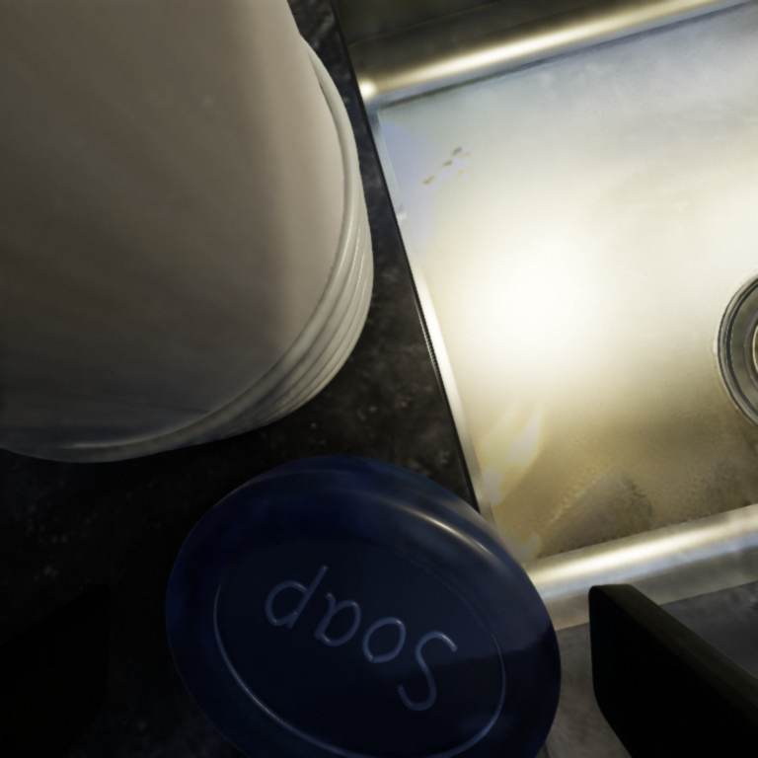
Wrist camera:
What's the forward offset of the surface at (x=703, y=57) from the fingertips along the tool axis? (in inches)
6.1 inches

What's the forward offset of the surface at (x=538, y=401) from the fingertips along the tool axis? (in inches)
6.2 inches

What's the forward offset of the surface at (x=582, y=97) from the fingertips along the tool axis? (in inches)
6.3 inches

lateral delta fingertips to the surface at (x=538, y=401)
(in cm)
right: 10.9 centimeters

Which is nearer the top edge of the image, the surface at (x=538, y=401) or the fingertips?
the surface at (x=538, y=401)

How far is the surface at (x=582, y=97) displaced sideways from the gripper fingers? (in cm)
right: 14.4 centimeters

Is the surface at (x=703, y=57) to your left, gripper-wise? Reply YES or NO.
NO

